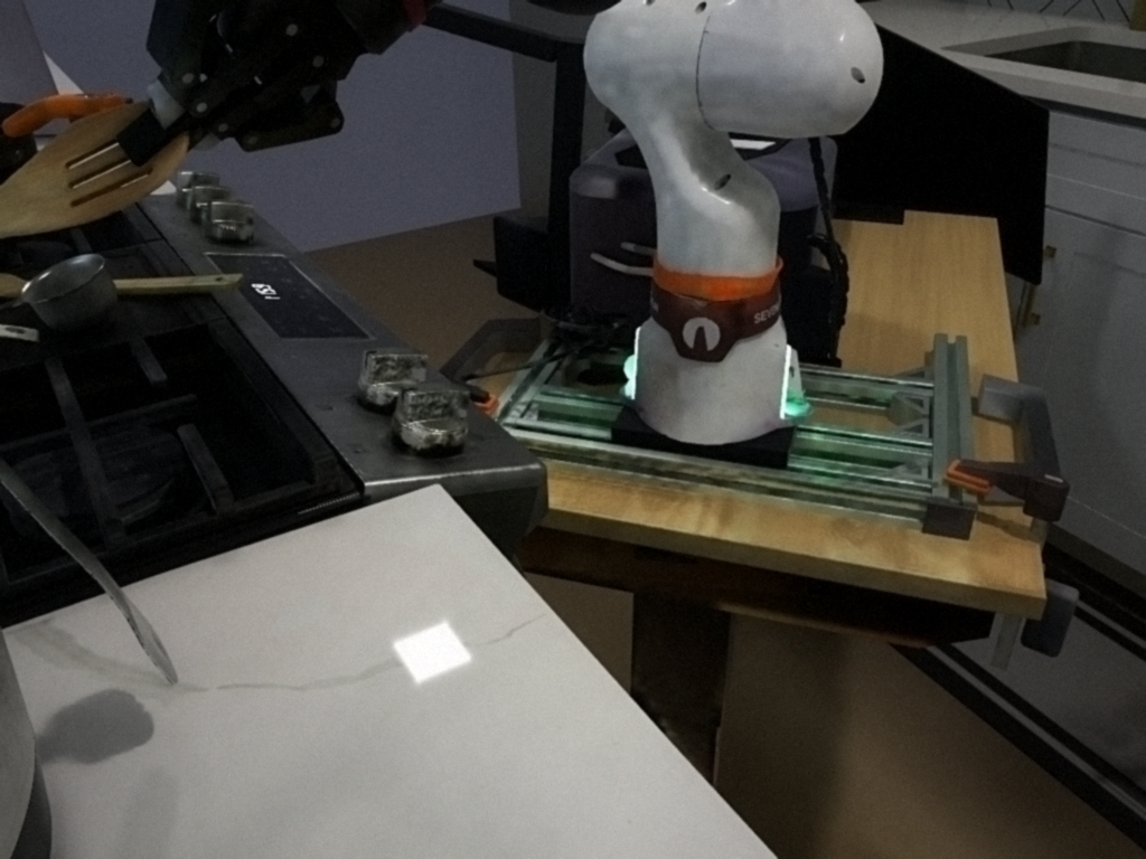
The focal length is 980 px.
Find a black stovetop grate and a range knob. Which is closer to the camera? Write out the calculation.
Black stovetop grate: at (122, 549), depth ~ 54.3 cm
Range knob: at (419, 408), depth ~ 65.3 cm
Depths: 54.3 < 65.3
Closer: black stovetop grate
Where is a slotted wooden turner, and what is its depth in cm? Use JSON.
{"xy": [48, 179], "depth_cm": 49.5}
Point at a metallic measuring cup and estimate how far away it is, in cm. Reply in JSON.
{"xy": [65, 283], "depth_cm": 79.9}
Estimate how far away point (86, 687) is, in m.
0.47
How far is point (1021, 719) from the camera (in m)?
1.61
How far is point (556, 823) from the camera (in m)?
0.40
